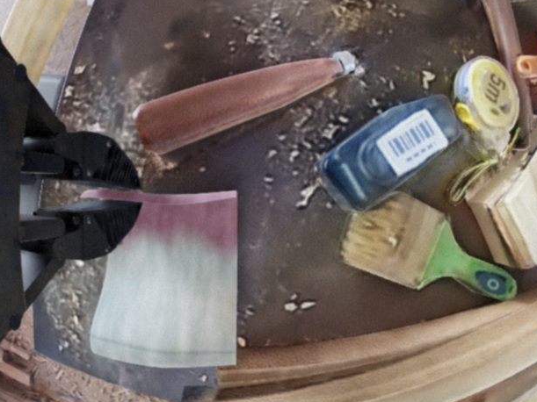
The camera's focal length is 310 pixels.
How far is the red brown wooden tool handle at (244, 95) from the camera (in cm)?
18.9
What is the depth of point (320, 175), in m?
0.187
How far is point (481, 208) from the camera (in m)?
0.187
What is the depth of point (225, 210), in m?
0.194
